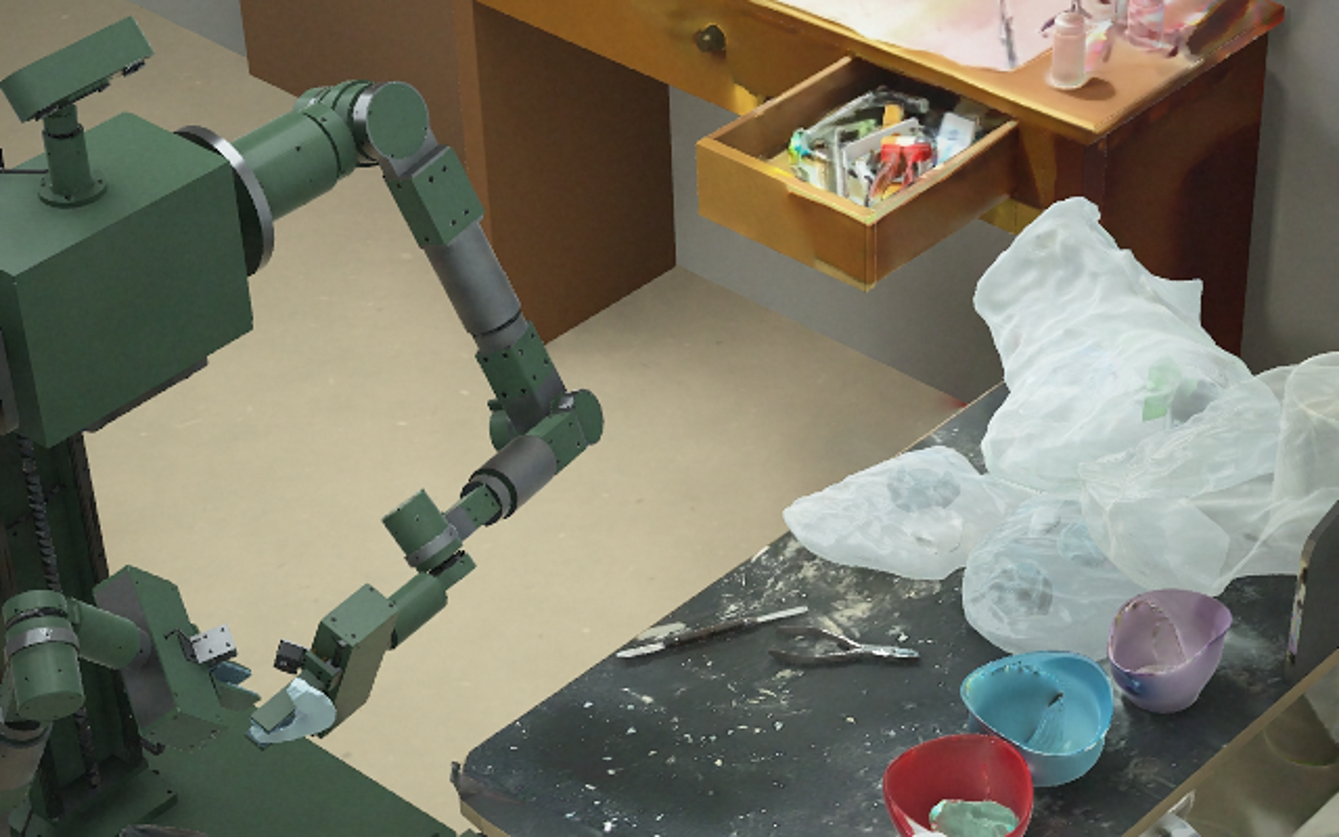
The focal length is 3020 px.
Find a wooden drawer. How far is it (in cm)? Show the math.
Position in the image: (852, 204)
Endpoints: (736, 119), (976, 219)
Apparent size = √((976 - 736)² + (219 - 119)²) = 260 px
True size ≈ 32.4 cm
Distance from the camera = focal length · true size / apparent size = 3020 · 32.4 / 260 = 376.3 cm
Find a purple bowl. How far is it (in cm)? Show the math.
Position in the image: (1149, 635)
Endpoints: (1144, 709), (1181, 590)
Apparent size = √((1181 - 1144)² + (709 - 590)²) = 125 px
True size ≈ 11.6 cm
Distance from the camera = focal length · true size / apparent size = 3020 · 11.6 / 125 = 280.3 cm
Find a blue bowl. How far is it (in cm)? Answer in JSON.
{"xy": [1065, 710], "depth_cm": 264.0}
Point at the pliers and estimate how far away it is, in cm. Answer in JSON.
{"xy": [896, 655], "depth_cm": 272.9}
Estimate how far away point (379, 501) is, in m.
4.505
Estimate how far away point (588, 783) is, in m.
2.617
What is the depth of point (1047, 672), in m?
2.637
